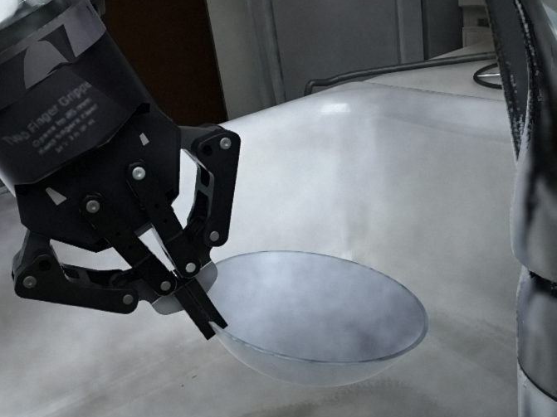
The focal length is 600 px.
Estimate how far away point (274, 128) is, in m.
0.601
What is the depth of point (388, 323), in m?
0.368
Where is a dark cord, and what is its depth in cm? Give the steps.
Pixel: (317, 83)
Edge pixels: (304, 88), (491, 51)
Size in pixels = √((491 - 304)² + (88 - 51)²) = 191 px
Physical size ≈ 22.3 cm
Depth = focal length · physical size / size in pixels = 600 · 22.3 / 191 = 70.1 cm
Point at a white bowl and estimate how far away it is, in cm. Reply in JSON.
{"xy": [302, 323], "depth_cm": 38.4}
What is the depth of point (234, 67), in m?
2.016
